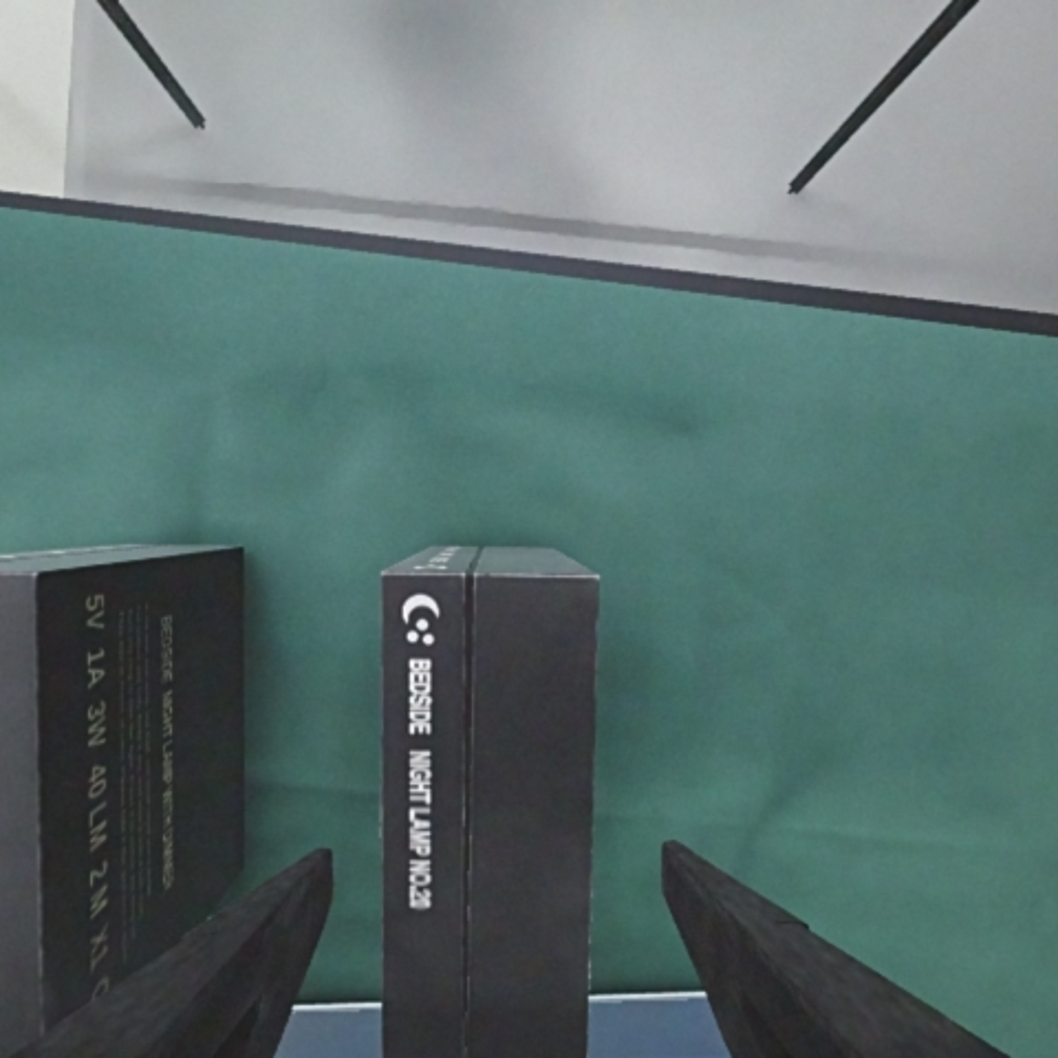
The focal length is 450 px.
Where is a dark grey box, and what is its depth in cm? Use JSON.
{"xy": [512, 633], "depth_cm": 10.9}
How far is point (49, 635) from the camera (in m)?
0.110
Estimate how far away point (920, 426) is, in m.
0.199
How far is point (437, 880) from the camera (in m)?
0.110
